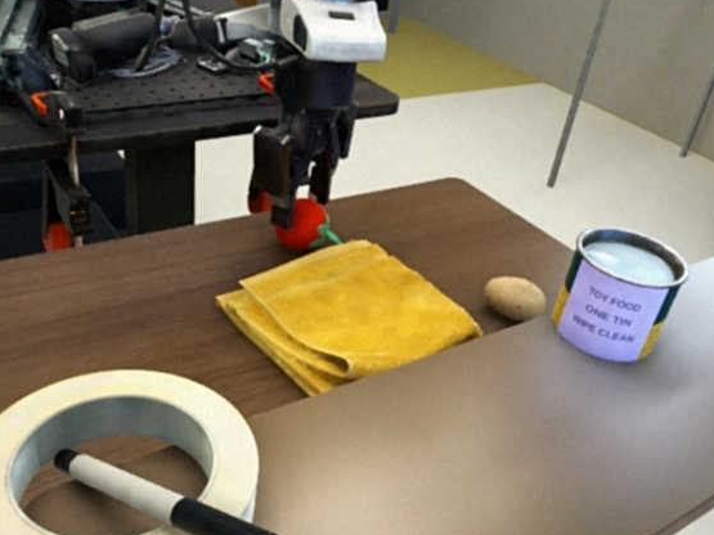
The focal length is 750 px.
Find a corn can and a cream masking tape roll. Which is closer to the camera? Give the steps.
Corn can: at (614, 324), depth ≈ 43.6 cm
Cream masking tape roll: at (119, 408), depth ≈ 33.5 cm
Depths: 33.5 < 43.6
Answer: cream masking tape roll
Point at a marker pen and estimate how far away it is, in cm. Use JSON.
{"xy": [111, 485], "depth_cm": 29.7}
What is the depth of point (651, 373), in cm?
44.5
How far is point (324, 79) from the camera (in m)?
0.64
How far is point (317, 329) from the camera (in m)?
0.62
